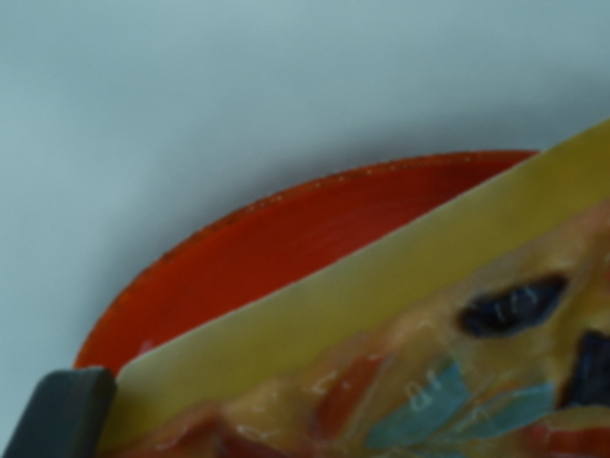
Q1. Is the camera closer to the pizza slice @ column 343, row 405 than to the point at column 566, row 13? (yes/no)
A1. yes

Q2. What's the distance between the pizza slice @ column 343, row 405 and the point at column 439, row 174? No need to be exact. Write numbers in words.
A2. three inches

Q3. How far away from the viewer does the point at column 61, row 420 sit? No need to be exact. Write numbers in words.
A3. three inches

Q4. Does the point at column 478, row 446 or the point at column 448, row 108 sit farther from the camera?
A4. the point at column 448, row 108

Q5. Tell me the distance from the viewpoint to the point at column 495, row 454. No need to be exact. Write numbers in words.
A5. three inches

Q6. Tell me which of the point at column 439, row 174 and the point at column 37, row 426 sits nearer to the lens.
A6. the point at column 37, row 426

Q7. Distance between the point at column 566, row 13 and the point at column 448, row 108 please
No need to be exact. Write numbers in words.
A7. one inch

